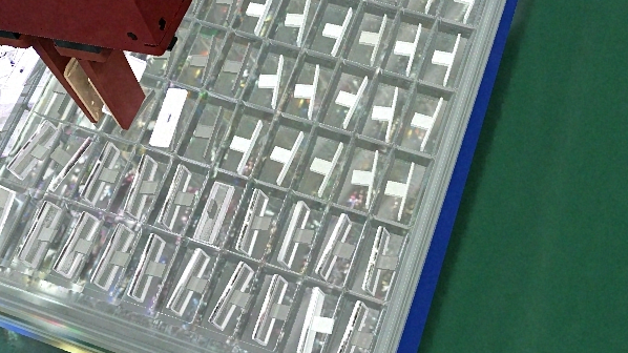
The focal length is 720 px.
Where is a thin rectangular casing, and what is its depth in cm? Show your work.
Location: (27, 160)
Endpoints: (15, 175), (55, 126)
Span in pixels = √((55 − 15)² + (175 − 126)²) = 63 px
Physical span ≈ 3.6 cm
Depth = focal length × physical span ÷ span in pixels = 720 × 3.6 ÷ 63 = 41.1 cm
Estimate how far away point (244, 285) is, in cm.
38.4
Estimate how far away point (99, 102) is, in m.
0.390
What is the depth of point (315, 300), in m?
0.369
